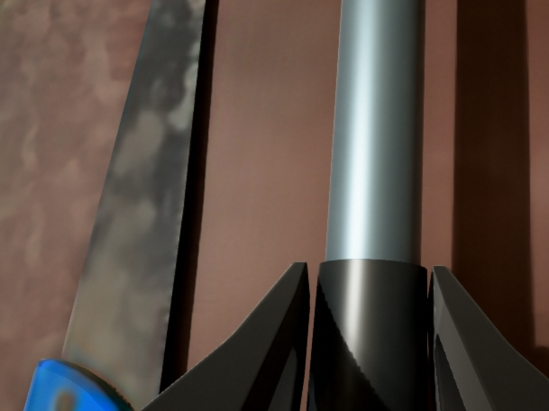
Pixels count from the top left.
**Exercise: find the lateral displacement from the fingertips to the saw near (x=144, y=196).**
8.3 cm left

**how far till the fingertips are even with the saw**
6.4 cm

